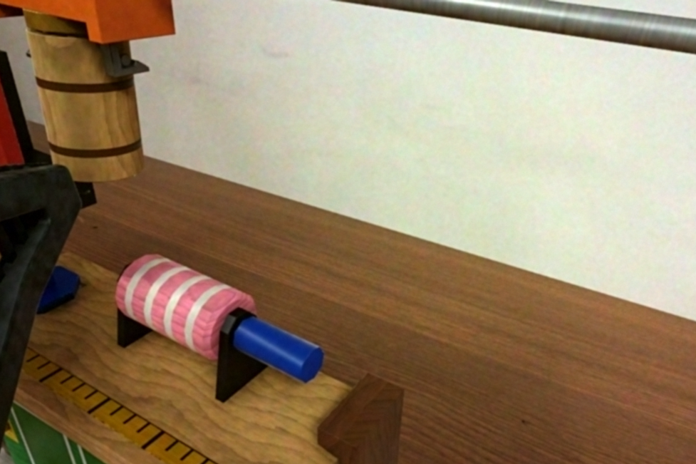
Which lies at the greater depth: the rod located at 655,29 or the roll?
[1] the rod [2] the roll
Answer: 2
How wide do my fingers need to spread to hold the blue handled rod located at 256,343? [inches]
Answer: 0.6 in
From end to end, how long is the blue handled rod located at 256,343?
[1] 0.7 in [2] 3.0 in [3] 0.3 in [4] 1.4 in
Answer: 4
